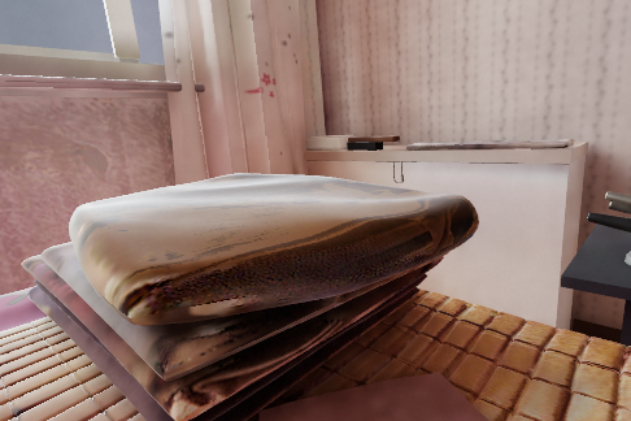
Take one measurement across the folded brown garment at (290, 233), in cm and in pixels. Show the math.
Physical span ≈ 22.5 cm
Endpoints: (83, 271), (471, 201)
Span in pixels = √((471 - 83)² + (271 - 201)²) = 394 px
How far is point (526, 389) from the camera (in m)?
0.231
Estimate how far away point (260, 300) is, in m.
0.182
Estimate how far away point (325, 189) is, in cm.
33.3
